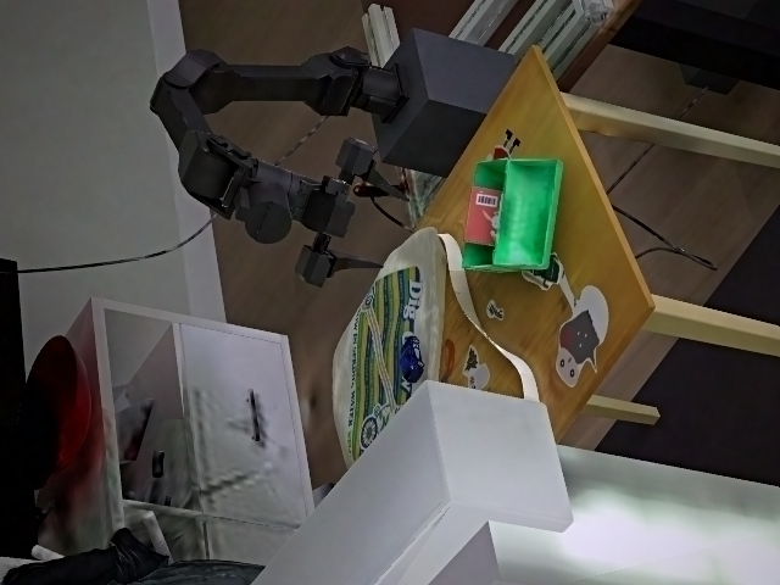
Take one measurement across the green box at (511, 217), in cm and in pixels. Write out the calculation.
True size: about 15.0 cm
Edge pixels: (504, 272), (520, 159)
Size in pixels = sqrt((520 - 504)^2 + (272 - 159)^2) = 114 px
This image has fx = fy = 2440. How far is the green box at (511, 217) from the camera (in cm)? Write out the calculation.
Depth = focal length * true size / size in pixels = 2440 * 15.0 / 114 = 321.1 cm
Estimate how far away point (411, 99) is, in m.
3.44
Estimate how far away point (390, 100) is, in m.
3.44
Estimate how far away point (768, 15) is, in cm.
412.3
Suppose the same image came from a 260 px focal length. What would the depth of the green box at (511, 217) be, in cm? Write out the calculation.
Depth = focal length * true size / size in pixels = 260 * 15.0 / 114 = 34.2 cm
